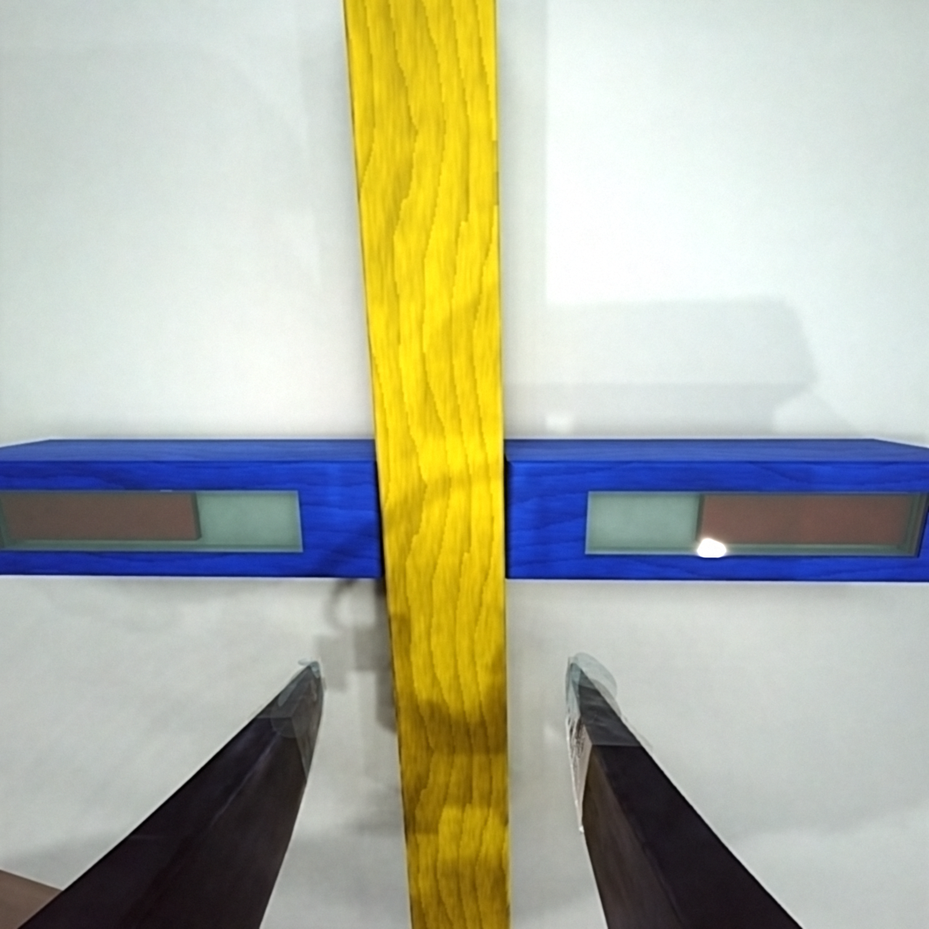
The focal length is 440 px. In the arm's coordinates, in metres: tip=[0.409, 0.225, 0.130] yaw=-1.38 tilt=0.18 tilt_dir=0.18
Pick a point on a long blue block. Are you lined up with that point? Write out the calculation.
Long blue block: at (856, 514)
Spot straight below the gripper: (454, 611)
Gap right in the picture: about 0.084 m
Gap up in the picture: about 0.041 m
Picture right, in the arm's axes = (cos(yaw), sin(yaw)) = (cos(-1.38), sin(-1.38)) = (0.190, -0.982)
Picture up, in the arm's axes = (-sin(yaw), cos(yaw)) = (0.982, 0.190)
Move = gap right * picture right + gap up * picture up = 0.084 * (0.190, -0.982) + 0.041 * (0.982, 0.190) = (0.056, -0.075) m
New position = tip + move = (0.409, 0.225) + (0.056, -0.075) = (0.465, 0.150) m
Distance to move = sqrt(0.056^2 + (-0.075)^2) = 0.094 m
Lined up (within 0.02 m)? 0.094 >= 0.02, so no
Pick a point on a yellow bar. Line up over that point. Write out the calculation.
Yellow bar: at (454, 227)
Spot straight below the gripper: (454, 611)
Gap right in the picture: about 0.003 m
Gap up in the picture: about 0.097 m
Picture right, in the arm's axes = (cos(yaw), sin(yaw)) = (cos(-1.38), sin(-1.38)) = (0.190, -0.982)
Picture up, in the arm's axes = (-sin(yaw), cos(yaw)) = (0.982, 0.190)
Move = gap right * picture right + gap up * picture up = 0.003 * (0.190, -0.982) + 0.097 * (0.982, 0.190) = (0.096, 0.015) m
New position = tip + move = (0.409, 0.225) + (0.096, 0.015) = (0.505, 0.240) m
Distance to move = sqrt(0.096^2 + 0.015^2) = 0.097 m
Lined up already (within 0.02 m)? 0.097 >= 0.02, so no
